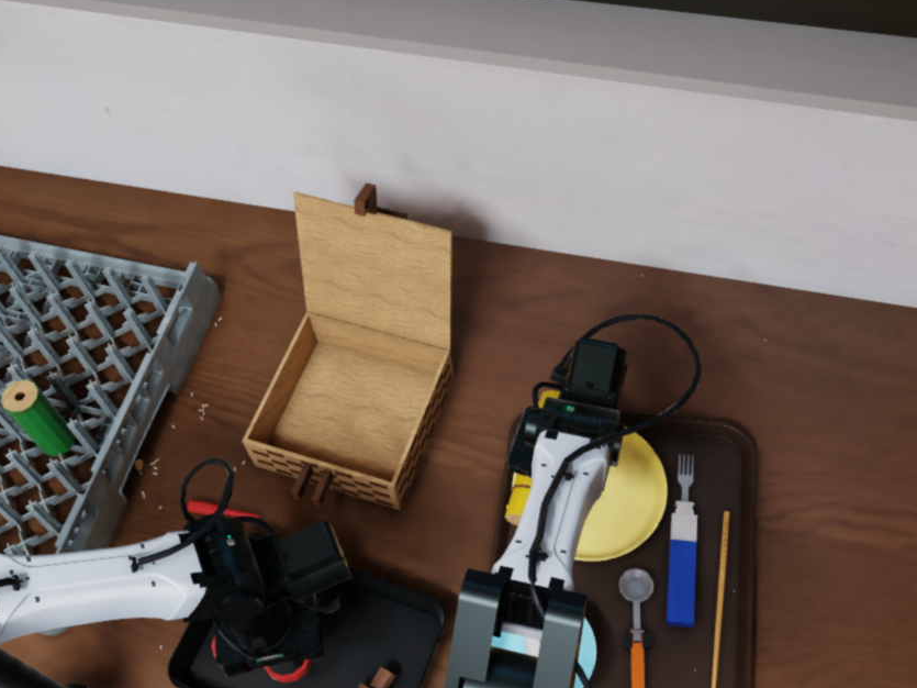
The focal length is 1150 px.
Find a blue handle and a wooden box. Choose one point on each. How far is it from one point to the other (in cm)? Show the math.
Blue handle: pixel (681, 617), depth ≈ 127.7 cm
Wooden box: pixel (322, 409), depth ≈ 145.0 cm
Gap in the image plane ≈ 48.0 cm
Depth gap = 145.0 − 127.7 = 17.3 cm
Total distance = √(gap in the image plane² + depth gap²) = √(48.0² + 17.3²) = 51.0 cm
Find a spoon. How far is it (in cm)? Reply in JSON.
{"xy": [637, 592], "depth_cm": 130.5}
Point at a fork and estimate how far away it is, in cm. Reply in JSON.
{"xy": [688, 532], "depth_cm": 133.2}
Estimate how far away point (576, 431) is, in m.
1.00
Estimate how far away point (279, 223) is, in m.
1.61
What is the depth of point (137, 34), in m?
1.38
